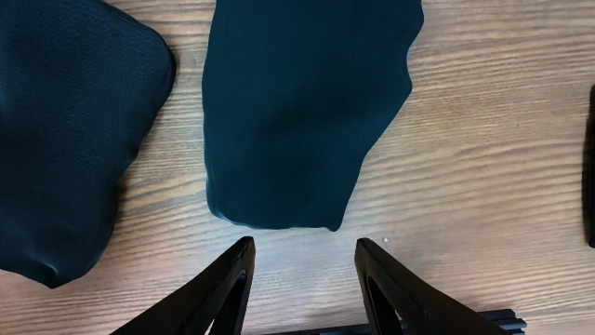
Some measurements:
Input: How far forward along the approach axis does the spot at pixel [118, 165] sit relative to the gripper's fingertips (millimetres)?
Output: 80
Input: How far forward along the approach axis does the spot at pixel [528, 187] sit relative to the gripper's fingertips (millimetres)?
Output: 123
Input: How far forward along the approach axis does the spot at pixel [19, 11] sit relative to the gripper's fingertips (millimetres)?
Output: 83
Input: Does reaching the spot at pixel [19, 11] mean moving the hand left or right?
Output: left
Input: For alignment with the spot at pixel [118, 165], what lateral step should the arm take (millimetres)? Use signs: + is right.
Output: -151
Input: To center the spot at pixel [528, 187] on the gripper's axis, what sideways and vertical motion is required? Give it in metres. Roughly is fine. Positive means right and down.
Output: [+0.23, +0.03]
